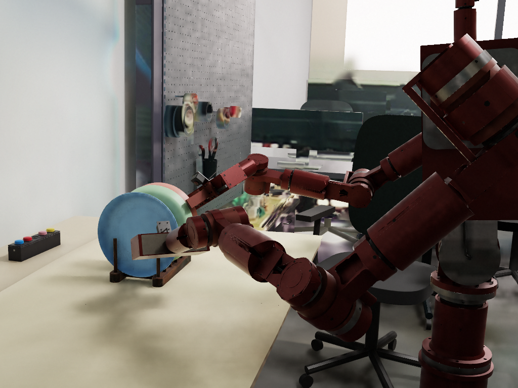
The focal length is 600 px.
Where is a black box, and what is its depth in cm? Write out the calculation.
Position in the image: (29, 248)
Edge pixels: (30, 236), (37, 254)
Apparent size = √((37 − 30)² + (254 − 236)²) = 19 px
Real size ≈ 5.1 cm
Distance from the camera = focal length × real size / apparent size = 600 × 5.1 / 19 = 161.1 cm
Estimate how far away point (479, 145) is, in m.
0.966
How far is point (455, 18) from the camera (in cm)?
110.3
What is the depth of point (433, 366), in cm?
118.0
